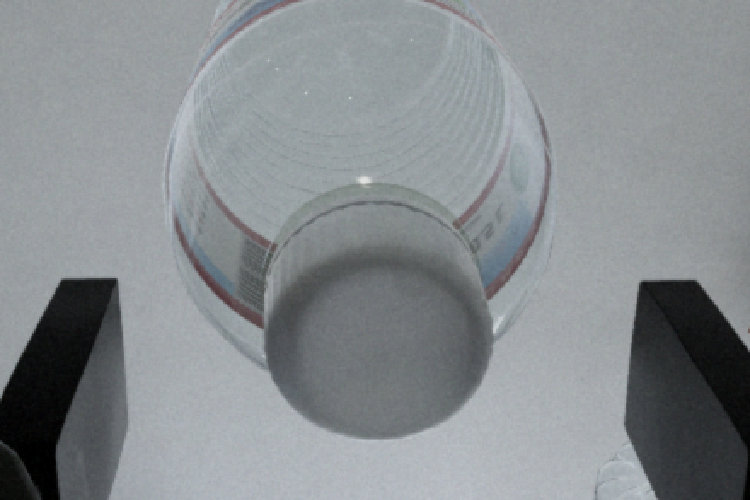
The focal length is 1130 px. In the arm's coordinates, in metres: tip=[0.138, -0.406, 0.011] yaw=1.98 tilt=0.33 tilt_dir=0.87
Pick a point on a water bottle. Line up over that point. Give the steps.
Water bottle: at (283, 89)
Going straight down, the gripper lands at: (351, 249)
Gap right in the picture ≈ -0.008 m
Gap up in the picture ≈ 0.017 m
Picture right, in the arm's axes = (cos(yaw), sin(yaw)) = (cos(1.98), sin(1.98)) = (-0.398, 0.917)
Picture up, in the arm's axes = (-sin(yaw), cos(yaw)) = (-0.917, -0.398)
Move = gap right · picture right + gap up · picture up = -0.008 · (-0.398, 0.917) + 0.017 · (-0.917, -0.398) = (-0.012, -0.014) m
Target = tip + move = (0.138, -0.406) + (-0.012, -0.014) = (0.126, -0.420) m
Distance to move = √((-0.012)² + (-0.014)²) = 0.018 m
Lined up before the move (within 0.02 m)? 0.018 < 0.02, so yes
